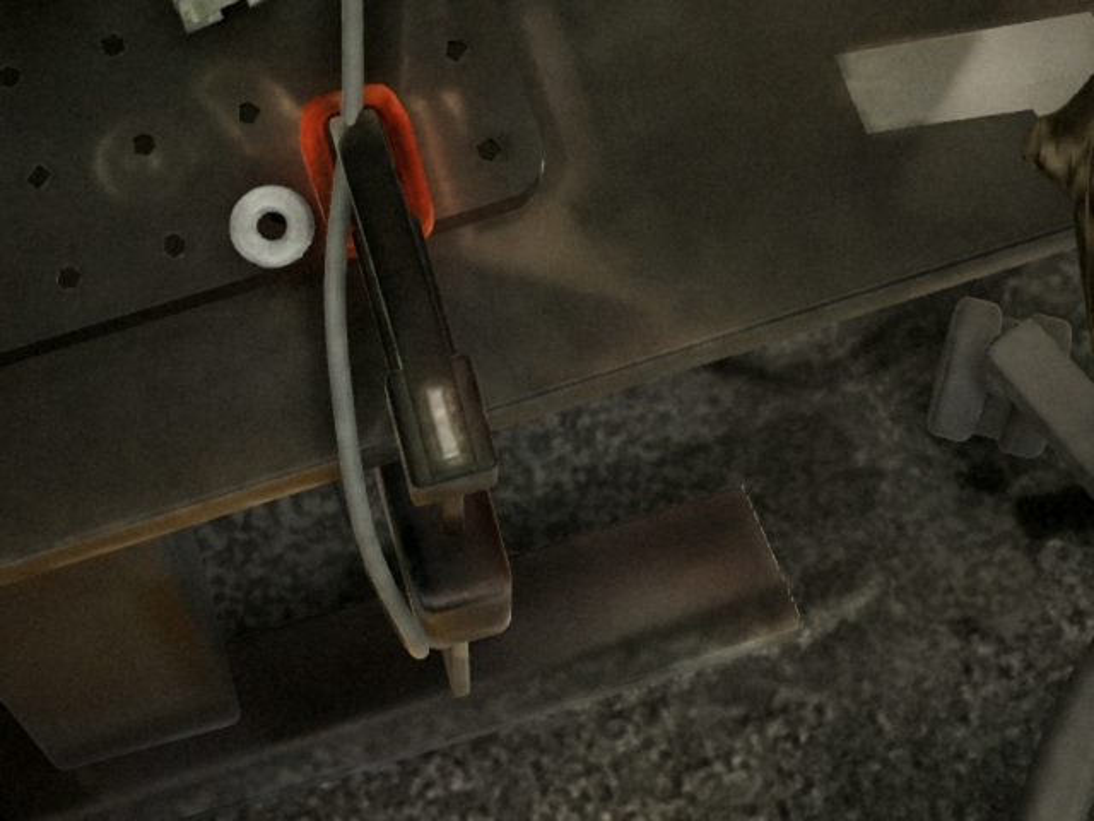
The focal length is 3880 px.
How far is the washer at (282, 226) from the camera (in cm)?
91.3
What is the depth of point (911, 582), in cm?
174.5
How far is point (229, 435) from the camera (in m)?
0.90
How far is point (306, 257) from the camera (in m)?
0.90
